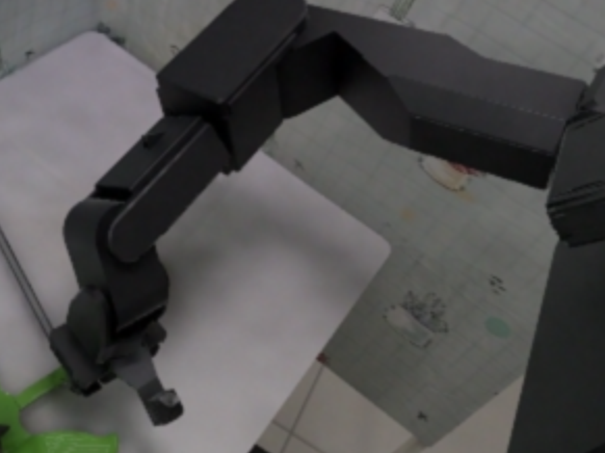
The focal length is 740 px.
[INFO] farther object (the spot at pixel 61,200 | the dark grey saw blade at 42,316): The spot at pixel 61,200.
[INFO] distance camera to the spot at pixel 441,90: 654 mm.
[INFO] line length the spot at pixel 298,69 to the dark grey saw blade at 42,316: 397 mm.
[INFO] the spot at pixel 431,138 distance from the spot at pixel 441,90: 44 mm.
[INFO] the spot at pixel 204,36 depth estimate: 694 mm.
